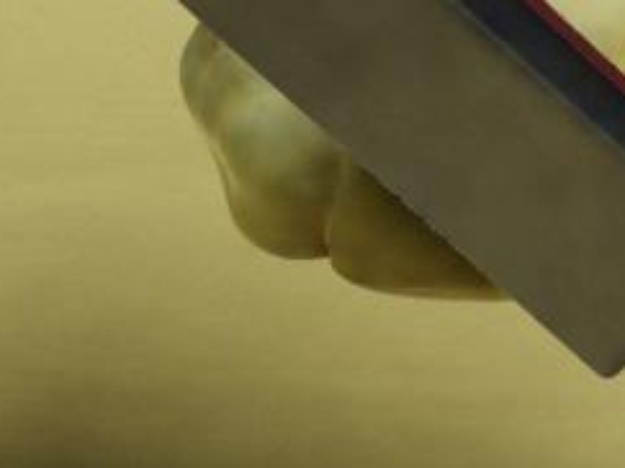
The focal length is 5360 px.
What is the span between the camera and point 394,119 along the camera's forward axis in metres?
0.40

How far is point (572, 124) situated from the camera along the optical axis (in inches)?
15.48

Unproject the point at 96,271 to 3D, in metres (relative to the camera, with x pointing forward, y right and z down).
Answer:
(0.621, -0.025, 0.004)

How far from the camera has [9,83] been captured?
0.66 m

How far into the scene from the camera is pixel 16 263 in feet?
2.04

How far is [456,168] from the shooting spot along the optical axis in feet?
1.31

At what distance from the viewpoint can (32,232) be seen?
0.63m

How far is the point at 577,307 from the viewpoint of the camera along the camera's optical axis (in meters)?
0.40

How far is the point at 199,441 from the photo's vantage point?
588 mm

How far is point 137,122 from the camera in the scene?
0.65m
